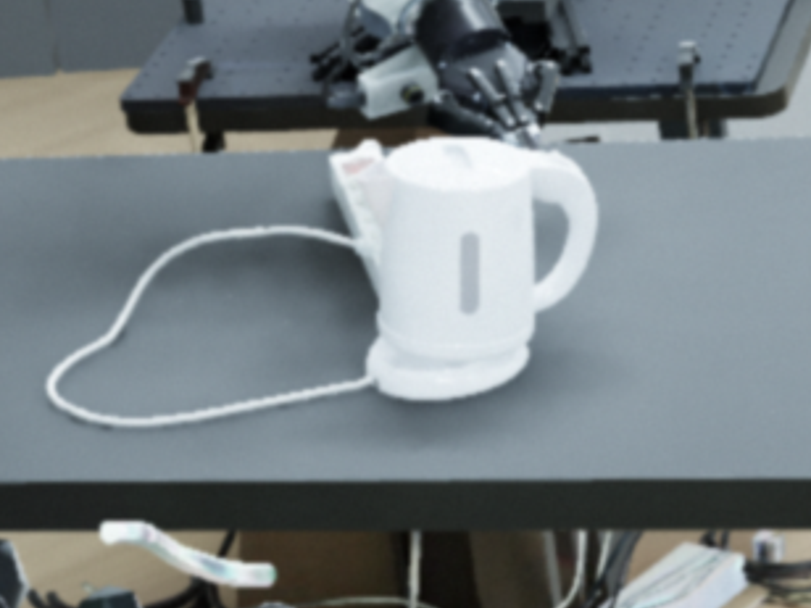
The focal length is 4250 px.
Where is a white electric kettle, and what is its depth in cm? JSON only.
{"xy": [454, 298], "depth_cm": 352.3}
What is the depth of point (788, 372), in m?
3.51
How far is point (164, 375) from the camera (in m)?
3.67
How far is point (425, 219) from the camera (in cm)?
350.8
